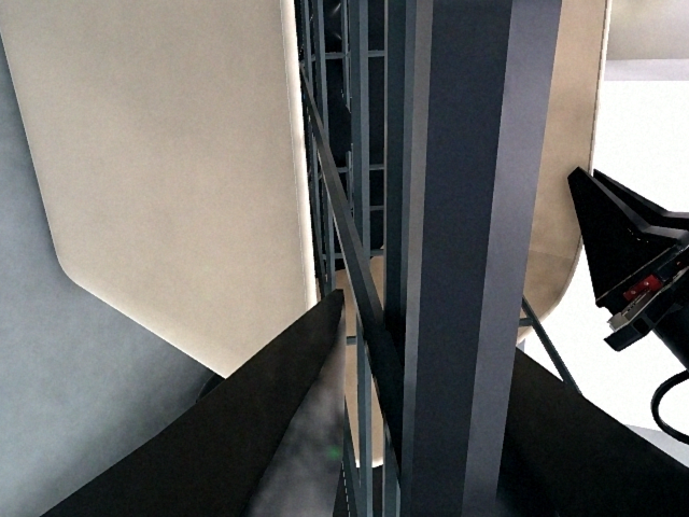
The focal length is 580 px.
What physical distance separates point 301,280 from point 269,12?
3.06 inches

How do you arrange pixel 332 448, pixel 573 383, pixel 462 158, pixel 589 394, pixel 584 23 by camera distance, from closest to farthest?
1. pixel 462 158
2. pixel 332 448
3. pixel 573 383
4. pixel 584 23
5. pixel 589 394

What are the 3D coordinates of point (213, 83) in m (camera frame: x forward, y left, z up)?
(0.184, 0.041, 0.055)

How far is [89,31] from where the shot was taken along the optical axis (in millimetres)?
231

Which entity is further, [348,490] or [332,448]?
[348,490]

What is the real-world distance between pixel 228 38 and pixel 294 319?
8.9cm

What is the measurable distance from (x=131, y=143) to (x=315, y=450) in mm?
208

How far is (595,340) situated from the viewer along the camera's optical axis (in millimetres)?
1498

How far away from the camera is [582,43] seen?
334 mm

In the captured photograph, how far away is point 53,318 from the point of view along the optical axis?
0.357 metres

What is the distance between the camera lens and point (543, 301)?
0.359 meters

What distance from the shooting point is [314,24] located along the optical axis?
187 mm

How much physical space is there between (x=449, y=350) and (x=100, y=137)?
259 millimetres

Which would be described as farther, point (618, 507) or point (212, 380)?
point (212, 380)

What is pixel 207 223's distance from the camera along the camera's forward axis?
8.35 inches

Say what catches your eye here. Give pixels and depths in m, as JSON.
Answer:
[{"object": "wire rack", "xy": [451, 265], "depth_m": 0.024}]

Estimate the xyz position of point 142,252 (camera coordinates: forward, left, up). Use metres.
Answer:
(0.259, 0.089, 0.003)

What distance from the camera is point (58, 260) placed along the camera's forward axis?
0.345 m
